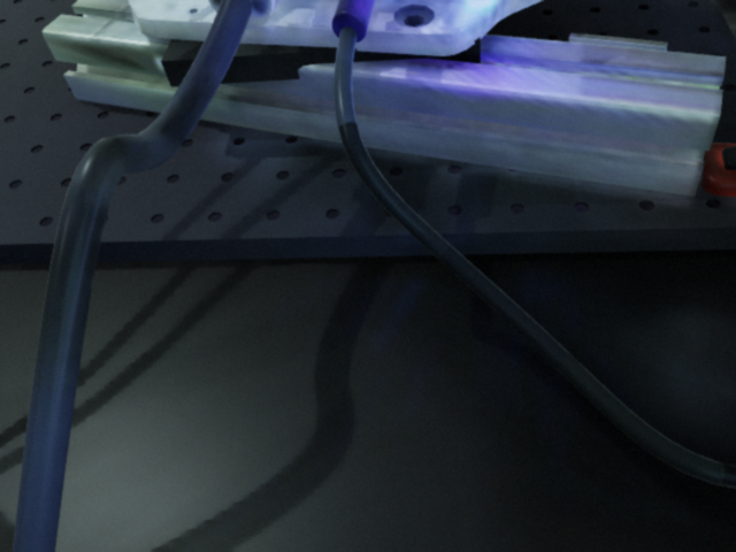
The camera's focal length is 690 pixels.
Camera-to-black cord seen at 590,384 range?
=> 20.6 centimeters
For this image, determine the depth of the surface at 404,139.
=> 30.2 centimeters
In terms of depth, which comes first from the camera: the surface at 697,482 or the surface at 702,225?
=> the surface at 697,482
